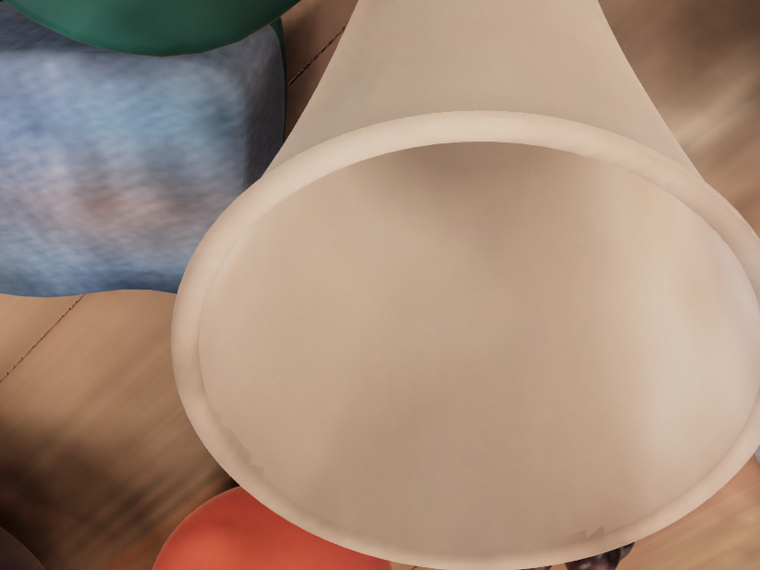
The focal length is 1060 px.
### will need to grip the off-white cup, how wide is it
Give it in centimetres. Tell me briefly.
8.3 cm, roughly.

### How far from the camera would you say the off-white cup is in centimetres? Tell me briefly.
Estimated at 19.6 cm.

